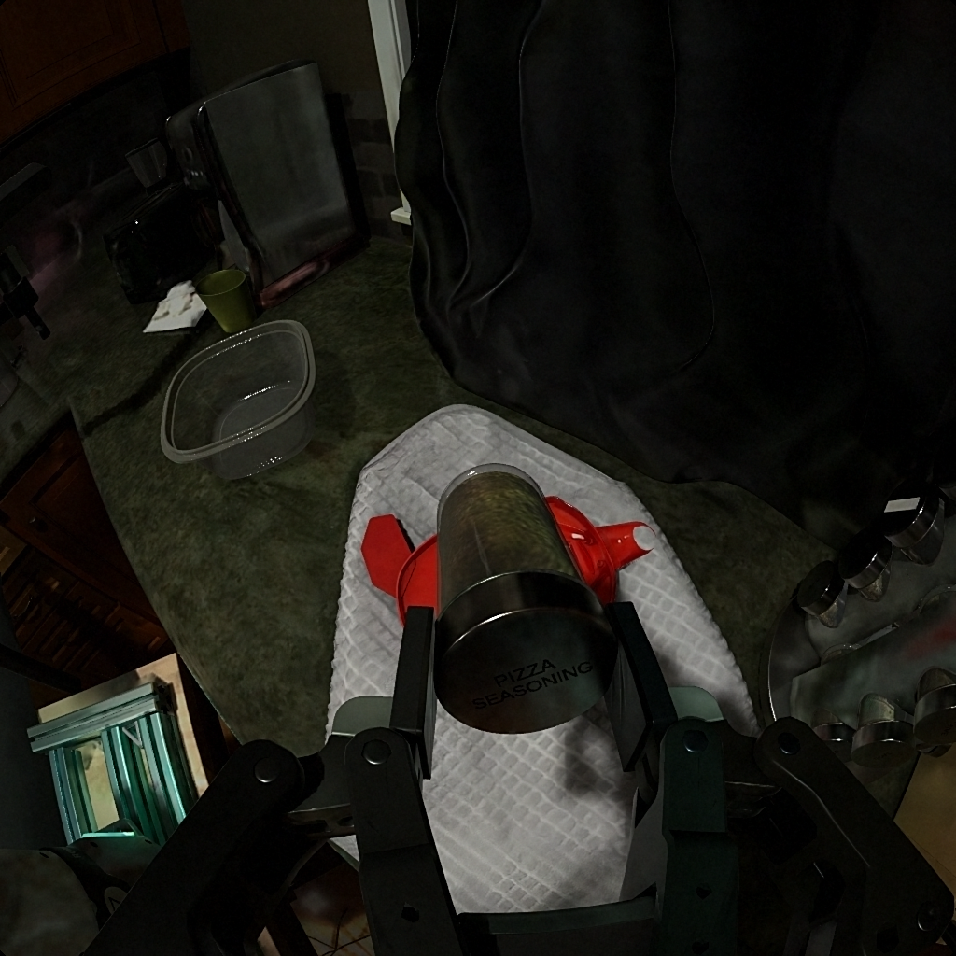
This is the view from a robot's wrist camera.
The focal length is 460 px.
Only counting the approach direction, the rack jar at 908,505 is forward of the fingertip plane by 7.6 centimetres.
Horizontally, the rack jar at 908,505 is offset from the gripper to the right.
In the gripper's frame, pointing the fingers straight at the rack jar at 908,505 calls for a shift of 24.3 centimetres right and 1.3 centimetres down.
